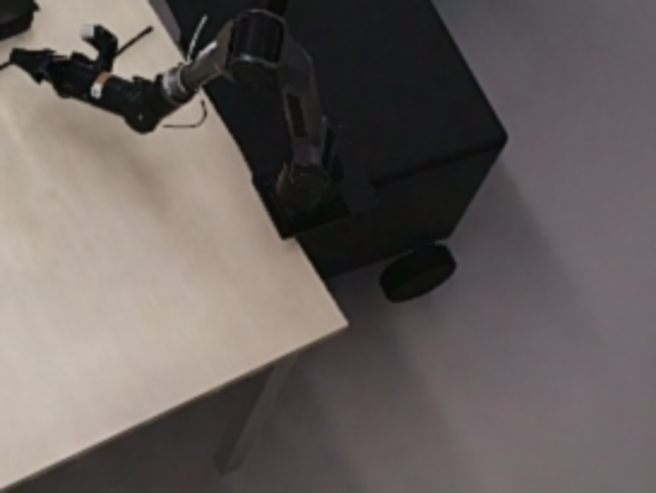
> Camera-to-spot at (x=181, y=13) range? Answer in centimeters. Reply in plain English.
That's 304 centimetres.
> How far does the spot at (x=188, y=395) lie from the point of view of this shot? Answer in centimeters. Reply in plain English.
Depth: 275 centimetres.
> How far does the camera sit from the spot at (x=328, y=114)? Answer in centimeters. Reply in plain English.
The depth is 301 centimetres.
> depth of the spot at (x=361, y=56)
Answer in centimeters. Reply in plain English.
Looks like 337 centimetres.
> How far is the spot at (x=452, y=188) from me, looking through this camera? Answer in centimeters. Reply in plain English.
I'd say 345 centimetres.
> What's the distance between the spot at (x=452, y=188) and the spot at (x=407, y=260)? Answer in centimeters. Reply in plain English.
Best guess: 24 centimetres.
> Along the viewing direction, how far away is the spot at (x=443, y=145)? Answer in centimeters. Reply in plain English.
332 centimetres from the camera.
